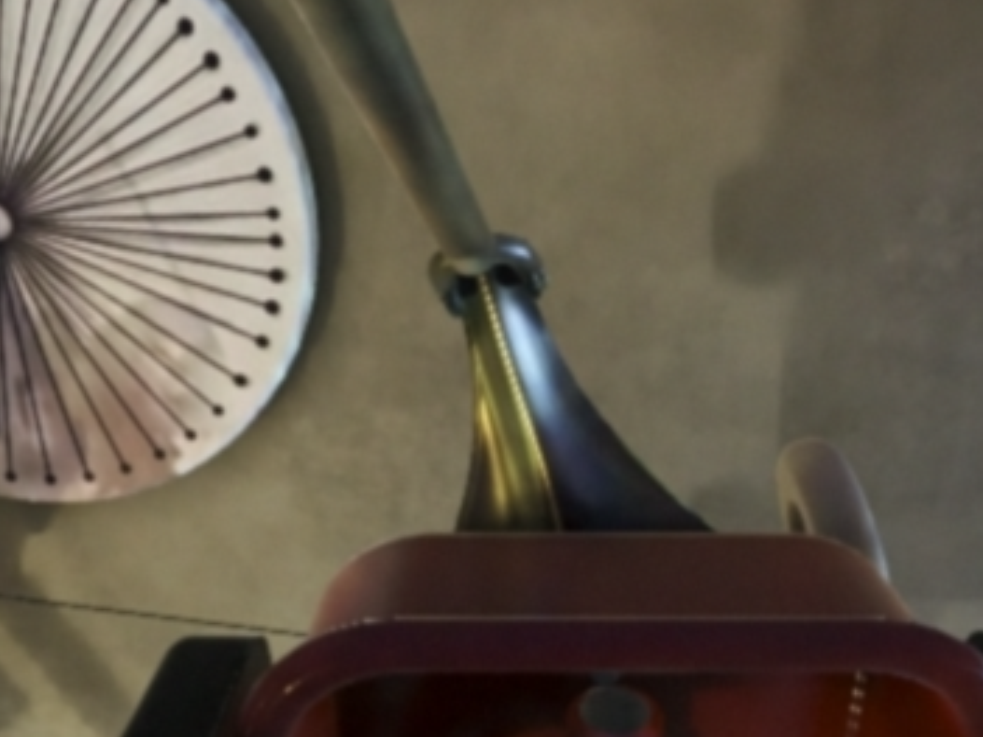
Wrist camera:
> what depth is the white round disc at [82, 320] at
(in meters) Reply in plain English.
The photo places the white round disc at [82, 320] at a depth of 0.166 m.
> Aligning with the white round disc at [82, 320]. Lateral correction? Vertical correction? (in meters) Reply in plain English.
The in-plane displacement between the gripper axis and the white round disc at [82, 320] amounts to 0.082 m to the left and 0.003 m up.
